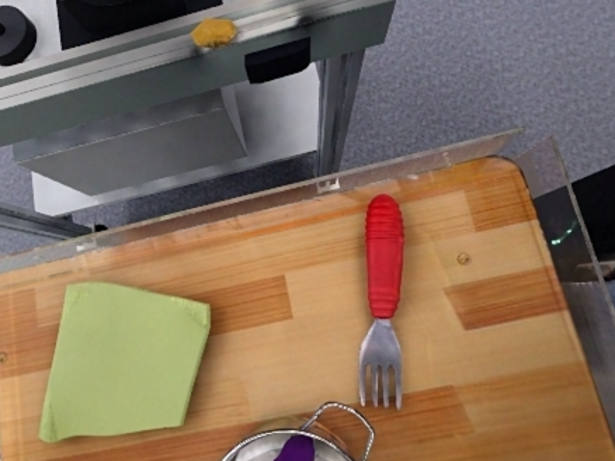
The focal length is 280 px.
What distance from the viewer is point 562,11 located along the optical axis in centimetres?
84.7

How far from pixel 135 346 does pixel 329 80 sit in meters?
0.326

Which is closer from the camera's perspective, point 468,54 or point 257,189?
point 257,189

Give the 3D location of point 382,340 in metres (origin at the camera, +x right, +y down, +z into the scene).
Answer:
(0.044, 0.071, 0.172)

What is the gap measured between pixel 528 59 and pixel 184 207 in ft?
3.187

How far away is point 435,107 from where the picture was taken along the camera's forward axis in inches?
31.05

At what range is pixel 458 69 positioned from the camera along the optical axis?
2.666ft

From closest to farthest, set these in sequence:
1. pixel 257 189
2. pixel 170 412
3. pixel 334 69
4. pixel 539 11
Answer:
pixel 170 412 < pixel 334 69 < pixel 257 189 < pixel 539 11

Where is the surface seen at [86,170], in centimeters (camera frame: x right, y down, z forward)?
(-38.9, -9.9, 45.8)

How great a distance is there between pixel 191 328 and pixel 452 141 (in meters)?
0.790

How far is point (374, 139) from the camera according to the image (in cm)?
76.9

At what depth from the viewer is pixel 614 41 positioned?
826 mm

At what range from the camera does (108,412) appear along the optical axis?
0.504ft

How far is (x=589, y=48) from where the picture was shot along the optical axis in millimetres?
822

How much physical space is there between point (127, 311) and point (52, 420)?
83mm

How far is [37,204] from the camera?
0.538 m

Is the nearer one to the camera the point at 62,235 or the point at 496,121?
the point at 62,235
